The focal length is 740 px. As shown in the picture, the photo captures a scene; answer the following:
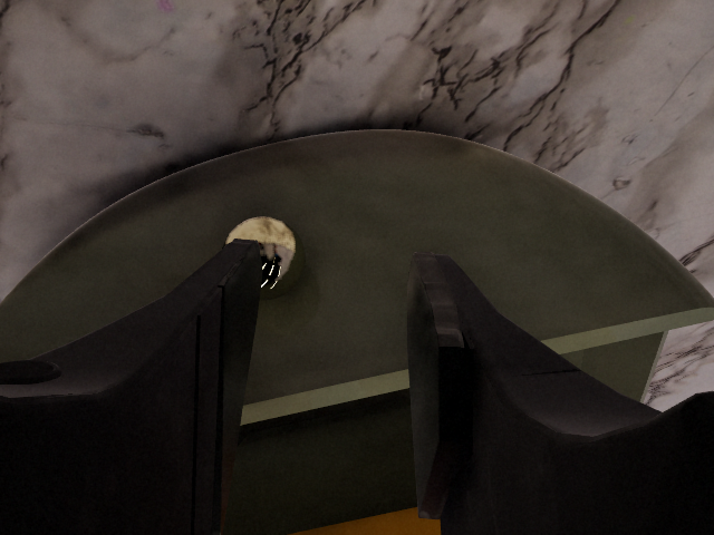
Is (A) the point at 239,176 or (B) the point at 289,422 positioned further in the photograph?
(B) the point at 289,422

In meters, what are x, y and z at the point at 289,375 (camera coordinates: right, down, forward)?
(-0.017, 0.027, 0.185)

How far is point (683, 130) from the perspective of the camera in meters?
0.27

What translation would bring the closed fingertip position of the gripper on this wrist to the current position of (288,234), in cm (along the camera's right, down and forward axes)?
(-1.5, -0.2, 4.6)

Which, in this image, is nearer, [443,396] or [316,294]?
[443,396]

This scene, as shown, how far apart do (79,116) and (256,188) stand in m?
0.06

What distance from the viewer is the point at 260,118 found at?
23.3cm

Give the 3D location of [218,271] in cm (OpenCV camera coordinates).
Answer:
(-2.3, 0.1, 12.3)

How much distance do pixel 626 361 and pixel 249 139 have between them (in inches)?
5.43

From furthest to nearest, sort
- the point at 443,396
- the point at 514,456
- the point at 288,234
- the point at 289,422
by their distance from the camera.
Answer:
the point at 289,422
the point at 288,234
the point at 443,396
the point at 514,456

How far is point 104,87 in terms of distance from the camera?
0.21m

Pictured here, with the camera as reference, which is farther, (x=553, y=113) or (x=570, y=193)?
(x=553, y=113)

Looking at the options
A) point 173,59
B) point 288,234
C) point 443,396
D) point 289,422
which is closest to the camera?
point 443,396

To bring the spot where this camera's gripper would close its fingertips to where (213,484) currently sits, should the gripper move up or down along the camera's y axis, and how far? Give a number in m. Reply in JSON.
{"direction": "down", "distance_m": 0.043}

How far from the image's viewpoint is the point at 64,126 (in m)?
0.22

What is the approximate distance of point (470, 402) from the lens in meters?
0.10

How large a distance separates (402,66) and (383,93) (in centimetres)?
1.1

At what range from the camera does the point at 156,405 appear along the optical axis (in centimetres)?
8.7

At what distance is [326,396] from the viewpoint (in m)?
0.19

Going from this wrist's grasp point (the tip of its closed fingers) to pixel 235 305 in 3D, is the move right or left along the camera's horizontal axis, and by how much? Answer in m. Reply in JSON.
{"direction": "left", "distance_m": 0.018}

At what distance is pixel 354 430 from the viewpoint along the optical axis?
13.90 inches

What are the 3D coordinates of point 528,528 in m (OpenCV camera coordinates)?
(0.016, 0.024, 0.068)

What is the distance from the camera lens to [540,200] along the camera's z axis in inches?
8.03

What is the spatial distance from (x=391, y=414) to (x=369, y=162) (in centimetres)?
16.7

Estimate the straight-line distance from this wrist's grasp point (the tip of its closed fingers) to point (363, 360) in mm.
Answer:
50

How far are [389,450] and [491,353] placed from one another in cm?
26.1

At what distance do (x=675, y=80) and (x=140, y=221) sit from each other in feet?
0.60
